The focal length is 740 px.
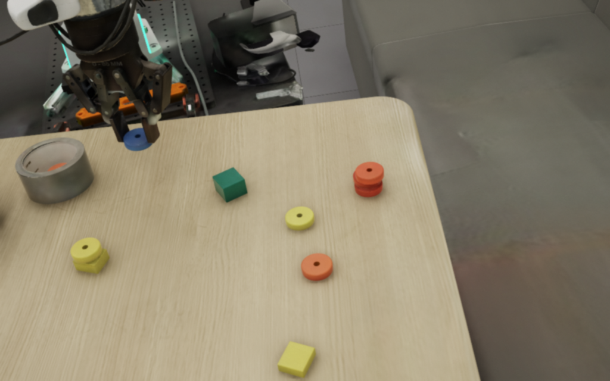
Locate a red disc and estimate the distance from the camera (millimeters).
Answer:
(366,169), 946 millimeters

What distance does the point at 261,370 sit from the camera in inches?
29.95

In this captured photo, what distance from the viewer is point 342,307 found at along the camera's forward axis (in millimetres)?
814

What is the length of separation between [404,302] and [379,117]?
0.363 metres

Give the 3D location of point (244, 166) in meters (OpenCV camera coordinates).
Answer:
(-0.085, -0.033, 1.035)

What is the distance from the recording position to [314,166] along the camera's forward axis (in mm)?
1016

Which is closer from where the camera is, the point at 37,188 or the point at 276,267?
the point at 276,267

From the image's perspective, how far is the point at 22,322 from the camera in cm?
85.4

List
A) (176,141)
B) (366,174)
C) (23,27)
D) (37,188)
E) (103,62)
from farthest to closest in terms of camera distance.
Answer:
(176,141), (37,188), (366,174), (103,62), (23,27)

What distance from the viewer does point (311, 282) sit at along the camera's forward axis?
0.848 meters

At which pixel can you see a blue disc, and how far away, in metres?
(138, 137), 0.922 metres

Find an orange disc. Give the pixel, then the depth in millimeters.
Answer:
(320, 269), 848 millimeters

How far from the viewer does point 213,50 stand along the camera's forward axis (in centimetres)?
145.2

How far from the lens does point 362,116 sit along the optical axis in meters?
1.098

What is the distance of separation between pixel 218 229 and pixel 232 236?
0.025 metres

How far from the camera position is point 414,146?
102.6 cm

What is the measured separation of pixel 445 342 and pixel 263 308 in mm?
204

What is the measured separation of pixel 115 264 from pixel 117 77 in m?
0.229

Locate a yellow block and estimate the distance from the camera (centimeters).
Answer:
[94,264], 89.2 centimeters

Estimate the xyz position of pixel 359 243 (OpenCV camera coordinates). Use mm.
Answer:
(66, 64, 888)

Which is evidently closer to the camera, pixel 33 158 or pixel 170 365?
pixel 170 365
